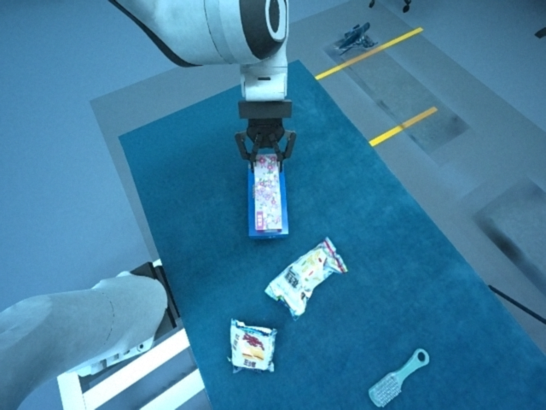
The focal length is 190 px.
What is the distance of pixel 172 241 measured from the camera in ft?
1.637

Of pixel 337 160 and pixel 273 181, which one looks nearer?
pixel 273 181

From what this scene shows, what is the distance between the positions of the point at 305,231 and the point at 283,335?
0.831ft

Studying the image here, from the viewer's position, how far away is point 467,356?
42.7 cm

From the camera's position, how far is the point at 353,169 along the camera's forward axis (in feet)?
1.887

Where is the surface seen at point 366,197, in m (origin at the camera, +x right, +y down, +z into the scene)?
(0.274, -0.021, 0.546)

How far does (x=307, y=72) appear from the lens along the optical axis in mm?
704

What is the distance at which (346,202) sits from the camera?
54.0cm

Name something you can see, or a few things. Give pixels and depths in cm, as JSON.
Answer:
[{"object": "pink floral box", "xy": [271, 204], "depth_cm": 42.1}, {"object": "white snack bag", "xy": [324, 260], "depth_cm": 43.5}, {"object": "white snack packet", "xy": [253, 355], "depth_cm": 39.5}, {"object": "light green brush", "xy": [375, 392], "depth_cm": 39.4}]

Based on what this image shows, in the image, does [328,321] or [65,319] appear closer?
[65,319]

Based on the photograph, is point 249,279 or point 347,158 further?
point 347,158

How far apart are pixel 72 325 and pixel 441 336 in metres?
0.705

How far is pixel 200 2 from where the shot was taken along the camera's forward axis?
212mm

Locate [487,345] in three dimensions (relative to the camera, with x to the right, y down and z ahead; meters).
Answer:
(0.500, 0.327, 0.434)

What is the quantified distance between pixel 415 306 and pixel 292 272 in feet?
1.049

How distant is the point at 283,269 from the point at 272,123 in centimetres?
34.7

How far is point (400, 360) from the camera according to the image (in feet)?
1.387

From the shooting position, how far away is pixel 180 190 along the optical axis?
54.6 centimetres
